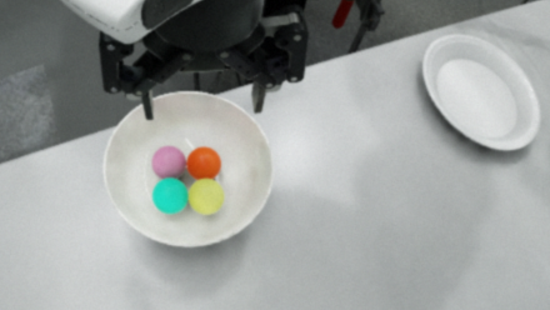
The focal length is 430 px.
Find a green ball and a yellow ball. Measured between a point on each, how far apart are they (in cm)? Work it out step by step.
Green ball: at (171, 189), depth ≈ 44.4 cm
Yellow ball: at (210, 200), depth ≈ 44.7 cm
Offset in the image plane ≈ 4.2 cm
Depth offset = 44.7 - 44.4 = 0.3 cm
Total distance = √(offset in the image plane² + depth offset²) = √(4.2² + 0.3²) = 4.2 cm
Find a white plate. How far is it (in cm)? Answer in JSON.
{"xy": [506, 120], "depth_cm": 61.4}
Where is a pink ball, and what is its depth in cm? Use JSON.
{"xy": [174, 164], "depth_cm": 46.3}
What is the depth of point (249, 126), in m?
0.479
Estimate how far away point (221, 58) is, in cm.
29.1
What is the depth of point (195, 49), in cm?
25.1
